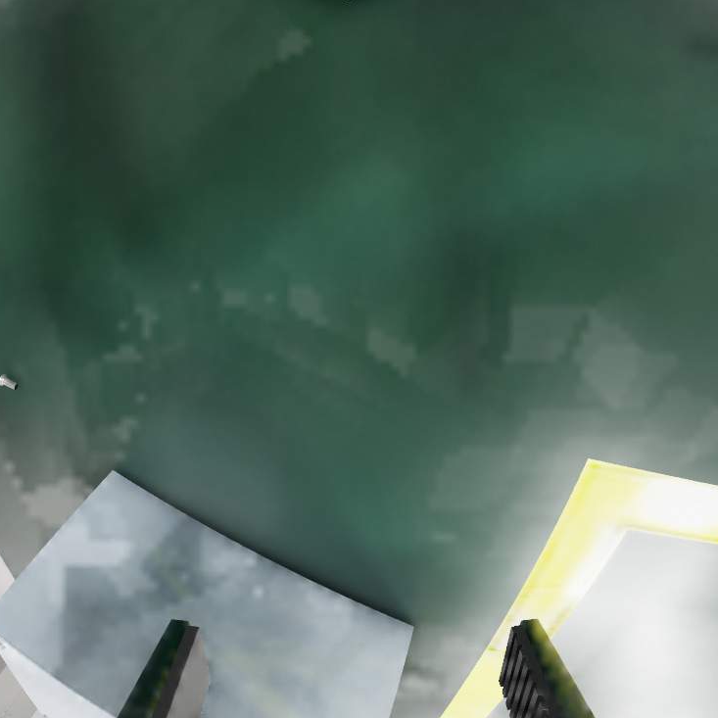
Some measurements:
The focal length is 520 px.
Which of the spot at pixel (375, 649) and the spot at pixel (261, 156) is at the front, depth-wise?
The spot at pixel (261, 156).

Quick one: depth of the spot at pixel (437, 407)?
About 138 mm.

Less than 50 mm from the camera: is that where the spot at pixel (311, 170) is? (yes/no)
No.

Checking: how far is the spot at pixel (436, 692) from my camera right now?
About 220 mm.

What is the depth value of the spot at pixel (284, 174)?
About 118 mm.

